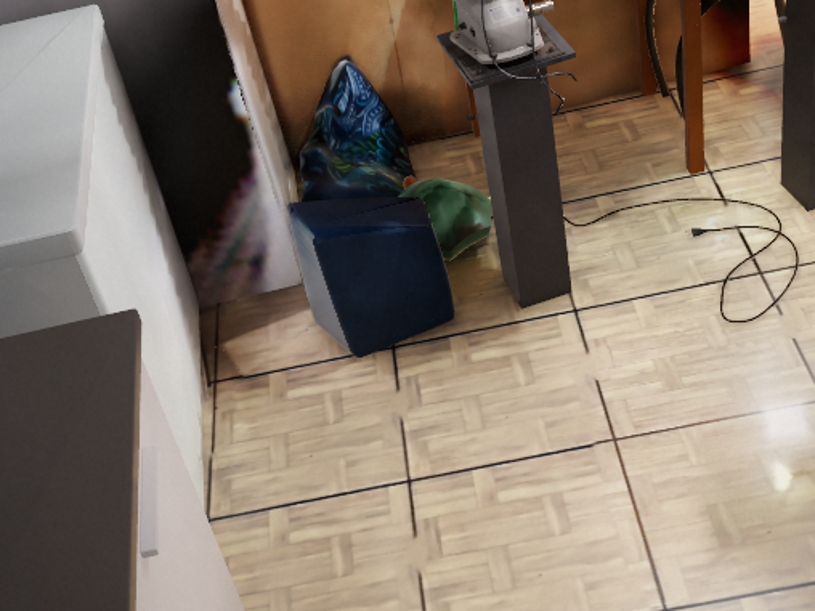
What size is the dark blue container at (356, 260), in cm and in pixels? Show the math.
Physical span ≈ 36.5 cm
Edges: (356, 199), (392, 344)
Span in pixels = √((392 − 356)² + (344 − 199)²) = 149 px
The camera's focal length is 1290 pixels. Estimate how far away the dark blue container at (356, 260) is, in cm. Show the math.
Distance from the camera = focal length × physical span ÷ span in pixels = 1290 × 36.5 ÷ 149 = 316.0 cm
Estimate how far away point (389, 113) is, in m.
3.68
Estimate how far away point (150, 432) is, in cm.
196.9
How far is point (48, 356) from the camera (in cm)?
192.8
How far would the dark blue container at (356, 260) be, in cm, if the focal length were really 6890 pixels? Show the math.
Distance from the camera = focal length × physical span ÷ span in pixels = 6890 × 36.5 ÷ 149 = 1687.8 cm
